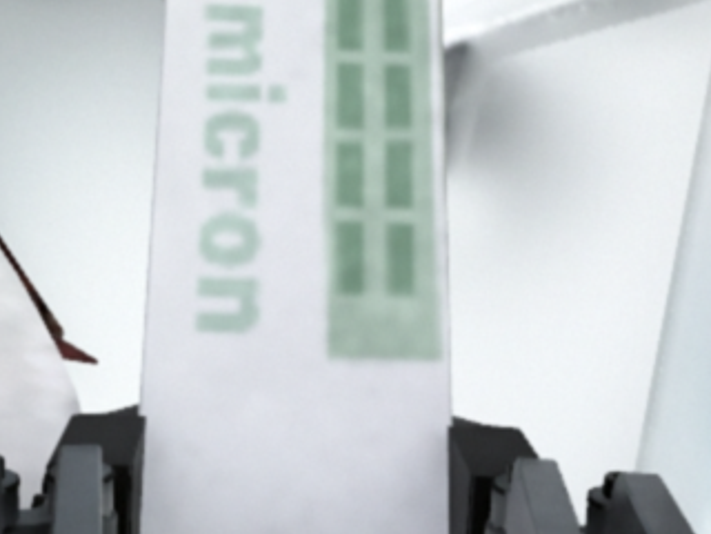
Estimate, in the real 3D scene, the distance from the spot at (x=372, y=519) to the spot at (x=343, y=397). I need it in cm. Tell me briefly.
It's about 2.1 centimetres.
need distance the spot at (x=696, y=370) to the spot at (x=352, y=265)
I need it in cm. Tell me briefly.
11.0 centimetres
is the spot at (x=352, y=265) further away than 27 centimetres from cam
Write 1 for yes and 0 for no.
0
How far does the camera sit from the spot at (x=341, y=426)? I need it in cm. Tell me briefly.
Its depth is about 20.0 centimetres.
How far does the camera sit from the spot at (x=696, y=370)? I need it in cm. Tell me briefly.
28.2 centimetres.
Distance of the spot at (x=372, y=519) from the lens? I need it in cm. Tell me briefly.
Its depth is about 19.5 centimetres.
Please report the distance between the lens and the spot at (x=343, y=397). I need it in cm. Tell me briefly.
Depth: 20.2 centimetres.
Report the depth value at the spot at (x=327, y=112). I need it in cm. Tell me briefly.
Maybe 21.9 centimetres.
